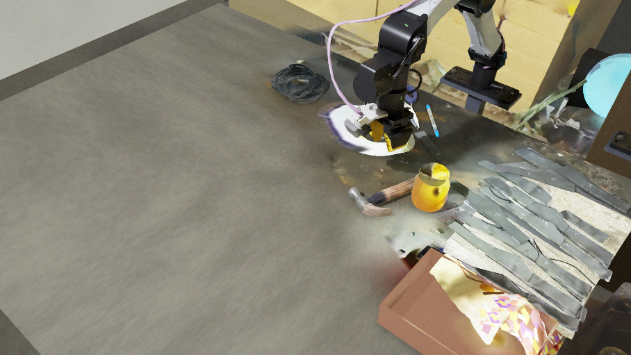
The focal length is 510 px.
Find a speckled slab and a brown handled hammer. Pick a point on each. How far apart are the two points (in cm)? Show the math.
Speckled slab: at (596, 211), depth ≈ 110.6 cm
Brown handled hammer: at (406, 188), depth ≈ 113.6 cm
Difference in the image plane ≈ 41.0 cm
Depth difference = 113.6 - 110.6 = 3.0 cm
Total distance = sqrt(difference in the image plane^2 + depth difference^2) = sqrt(41.0^2 + 3.0^2) = 41.1 cm
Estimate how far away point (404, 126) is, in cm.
106.5
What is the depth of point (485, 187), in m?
1.143
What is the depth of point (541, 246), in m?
1.037
